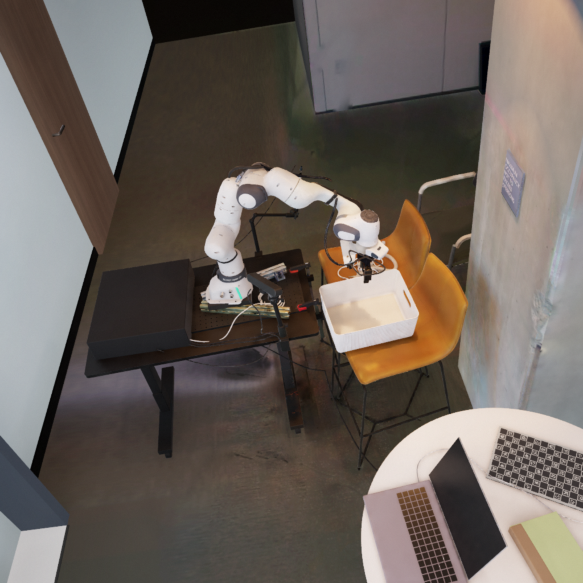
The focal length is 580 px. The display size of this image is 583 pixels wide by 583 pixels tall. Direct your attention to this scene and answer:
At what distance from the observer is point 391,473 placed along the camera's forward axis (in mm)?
1800

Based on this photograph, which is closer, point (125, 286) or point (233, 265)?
point (233, 265)

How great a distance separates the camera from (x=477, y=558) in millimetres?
1516

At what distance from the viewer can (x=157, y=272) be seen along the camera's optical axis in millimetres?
2826

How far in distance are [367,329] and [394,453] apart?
0.729 m

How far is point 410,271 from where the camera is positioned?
2.871 meters

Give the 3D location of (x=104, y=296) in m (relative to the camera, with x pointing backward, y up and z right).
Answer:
(-2.747, -0.026, -0.886)

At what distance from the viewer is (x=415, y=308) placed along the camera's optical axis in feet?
8.300

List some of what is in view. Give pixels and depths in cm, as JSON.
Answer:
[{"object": "white plastic basket", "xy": [352, 308], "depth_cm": 275.0}, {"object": "tan chair", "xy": [385, 361], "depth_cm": 252.6}, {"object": "black white rectangular board", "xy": [558, 476], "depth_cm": 172.5}, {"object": "laptop", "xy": [406, 513], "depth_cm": 169.3}, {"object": "round table", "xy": [449, 427], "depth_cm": 188.7}]

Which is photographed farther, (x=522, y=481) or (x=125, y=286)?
(x=125, y=286)

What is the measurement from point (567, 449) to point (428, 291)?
1.019 meters

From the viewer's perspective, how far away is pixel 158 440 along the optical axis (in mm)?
3105

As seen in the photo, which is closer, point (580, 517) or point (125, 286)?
point (580, 517)

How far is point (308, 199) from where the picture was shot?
2.217 meters

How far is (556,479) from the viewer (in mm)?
1719

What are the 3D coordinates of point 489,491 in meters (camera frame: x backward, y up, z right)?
(-1.725, -0.593, 0.590)

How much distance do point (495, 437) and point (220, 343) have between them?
1.250 meters

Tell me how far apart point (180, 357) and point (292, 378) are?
32.03 inches
